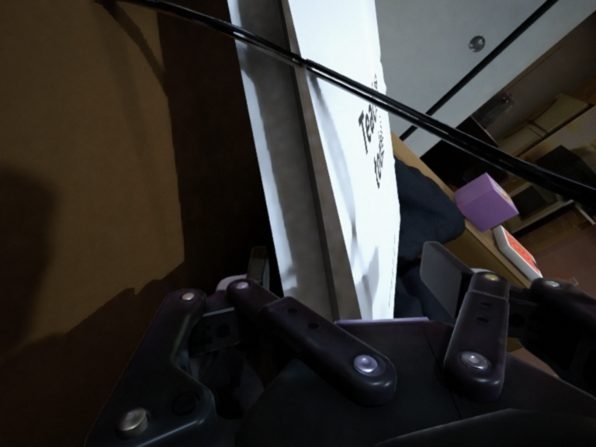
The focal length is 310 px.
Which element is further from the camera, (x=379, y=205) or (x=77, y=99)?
(x=379, y=205)

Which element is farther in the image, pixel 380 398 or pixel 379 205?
pixel 379 205

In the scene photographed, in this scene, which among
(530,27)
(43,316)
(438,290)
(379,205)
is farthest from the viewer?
(530,27)

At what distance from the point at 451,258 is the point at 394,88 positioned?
1.65 meters

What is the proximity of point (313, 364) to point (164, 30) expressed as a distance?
4.30 inches

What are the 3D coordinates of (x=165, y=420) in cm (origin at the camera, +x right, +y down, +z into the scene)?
(-2.7, 4.1, 6.4)

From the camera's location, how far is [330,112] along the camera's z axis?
10.6 cm

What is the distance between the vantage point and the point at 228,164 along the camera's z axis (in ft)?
0.57

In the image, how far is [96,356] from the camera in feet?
0.42

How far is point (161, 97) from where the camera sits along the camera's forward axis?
0.11 metres

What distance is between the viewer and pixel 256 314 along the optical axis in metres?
0.10

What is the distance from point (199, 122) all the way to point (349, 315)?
0.12 metres

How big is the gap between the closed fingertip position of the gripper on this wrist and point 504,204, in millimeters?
434

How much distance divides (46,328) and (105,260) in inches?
1.01

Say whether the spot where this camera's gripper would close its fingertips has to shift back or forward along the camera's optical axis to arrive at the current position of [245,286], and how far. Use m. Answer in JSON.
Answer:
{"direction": "back", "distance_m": 0.060}

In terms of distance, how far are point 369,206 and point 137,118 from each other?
0.11 m

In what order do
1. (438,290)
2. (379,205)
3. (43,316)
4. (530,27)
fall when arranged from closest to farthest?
(43,316)
(438,290)
(379,205)
(530,27)

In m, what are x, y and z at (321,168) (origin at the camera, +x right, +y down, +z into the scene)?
(0.008, -0.020, 0.110)

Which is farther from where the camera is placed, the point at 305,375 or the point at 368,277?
the point at 368,277

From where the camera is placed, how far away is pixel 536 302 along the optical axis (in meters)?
0.11

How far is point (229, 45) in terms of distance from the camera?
13.5 centimetres

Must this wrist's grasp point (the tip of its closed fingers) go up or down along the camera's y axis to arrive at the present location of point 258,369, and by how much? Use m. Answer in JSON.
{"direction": "down", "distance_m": 0.033}

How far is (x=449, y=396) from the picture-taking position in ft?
0.23

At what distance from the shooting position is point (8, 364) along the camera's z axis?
8.8 centimetres

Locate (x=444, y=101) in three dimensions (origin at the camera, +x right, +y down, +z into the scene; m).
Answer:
(0.736, -0.615, 1.546)

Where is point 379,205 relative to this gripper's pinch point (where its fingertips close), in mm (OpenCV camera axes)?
(26, -28, 16)

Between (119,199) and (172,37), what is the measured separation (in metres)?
0.06
